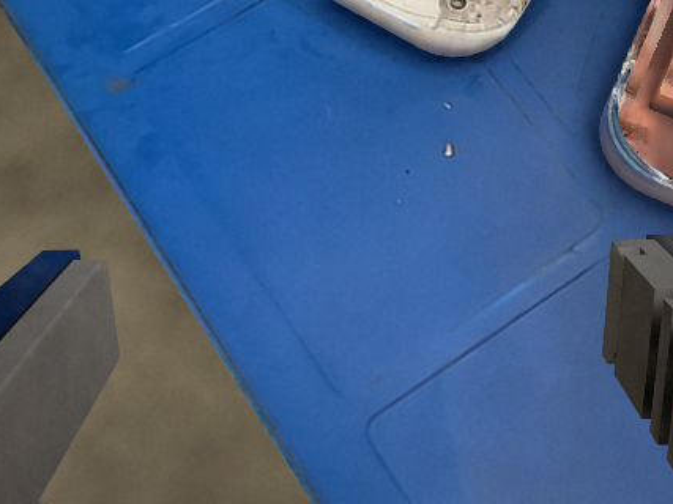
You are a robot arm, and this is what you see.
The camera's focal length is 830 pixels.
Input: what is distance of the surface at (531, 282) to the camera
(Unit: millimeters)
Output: Approximately 214 millimeters
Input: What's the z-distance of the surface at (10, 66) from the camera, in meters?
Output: Approximately 1.110 meters
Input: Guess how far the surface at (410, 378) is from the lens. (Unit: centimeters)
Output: Approximately 20.8 centimeters
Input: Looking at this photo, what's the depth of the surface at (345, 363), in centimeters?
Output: Approximately 20.9 centimeters
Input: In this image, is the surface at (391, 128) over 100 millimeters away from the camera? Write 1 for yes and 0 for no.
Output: 1
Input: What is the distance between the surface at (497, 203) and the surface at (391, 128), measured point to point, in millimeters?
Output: Approximately 35 millimeters
